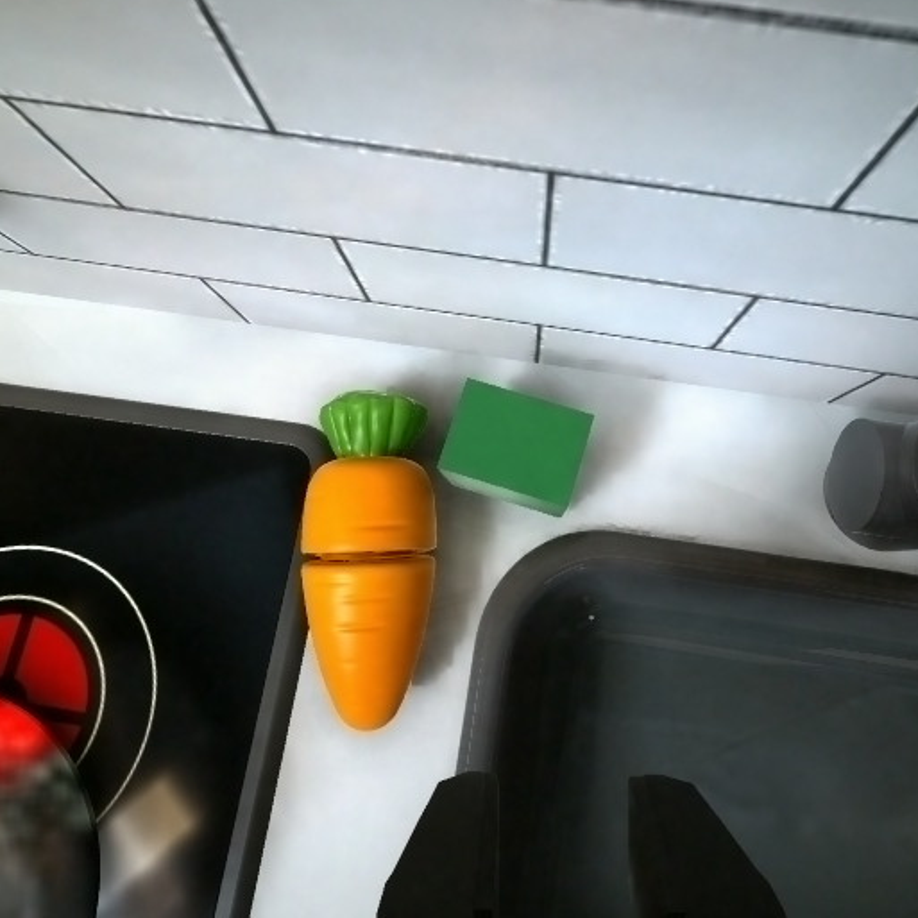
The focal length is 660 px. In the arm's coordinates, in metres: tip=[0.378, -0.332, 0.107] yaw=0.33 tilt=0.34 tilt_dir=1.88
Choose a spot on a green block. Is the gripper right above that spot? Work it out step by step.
Green block: pixel (498, 457)
Going straight down, the gripper lands at: (545, 700)
Offset right in the picture ~ -0.014 m
Offset up in the picture ~ 0.077 m
Picture right, in the arm's axes = (cos(yaw), sin(yaw)) = (cos(0.33), sin(0.33)) = (0.946, 0.324)
Picture up, in the arm's axes = (-sin(yaw), cos(yaw)) = (-0.324, 0.946)
Move = offset right * picture right + offset up * picture up = -0.014 * (0.946, 0.324) + 0.077 * (-0.324, 0.946) = (-0.038, 0.068) m
Goal = tip + move = (0.378, -0.332) + (-0.038, 0.068) = (0.340, -0.264) m
Distance to move = sqrt((-0.038)**2 + 0.068**2) = 0.078 m
Lined up (within 0.02 m)? 0.078 >= 0.02, so no
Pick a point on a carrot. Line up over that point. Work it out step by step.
Carrot: pixel (378, 605)
Going straight down, the gripper lands at: (545, 700)
Offset right in the picture ~ -0.045 m
Offset up in the picture ~ 0.039 m
Picture right, in the arm's axes = (cos(yaw), sin(yaw)) = (cos(0.33), sin(0.33)) = (0.946, 0.324)
Picture up, in the arm's axes = (-sin(yaw), cos(yaw)) = (-0.324, 0.946)
Move = offset right * picture right + offset up * picture up = -0.045 * (0.946, 0.324) + 0.039 * (-0.324, 0.946) = (-0.055, 0.022) m
Goal = tip + move = (0.378, -0.332) + (-0.055, 0.022) = (0.323, -0.310) m
Distance to move = sqrt((-0.055)**2 + 0.022**2) = 0.059 m
Lined up before the move (within 0.02 m)? 0.059 >= 0.02, so no
